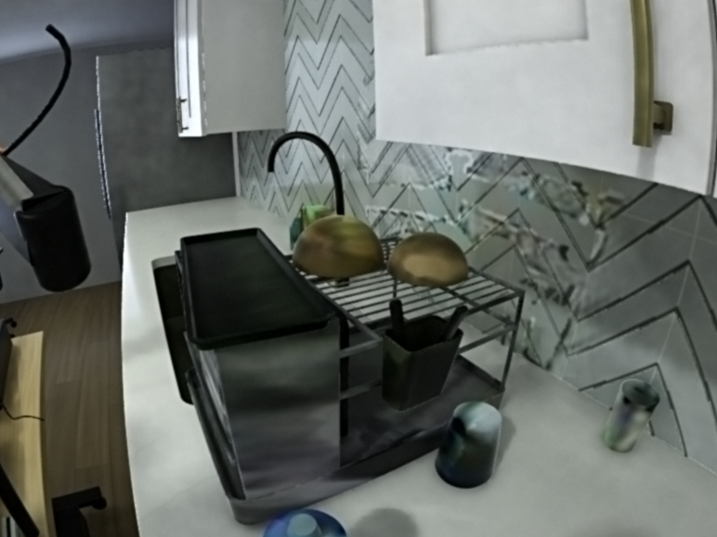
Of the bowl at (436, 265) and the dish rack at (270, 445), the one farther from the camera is the bowl.
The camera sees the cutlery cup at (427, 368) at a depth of 33.8 centimetres.
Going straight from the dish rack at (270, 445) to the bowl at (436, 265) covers 27.1 centimetres.
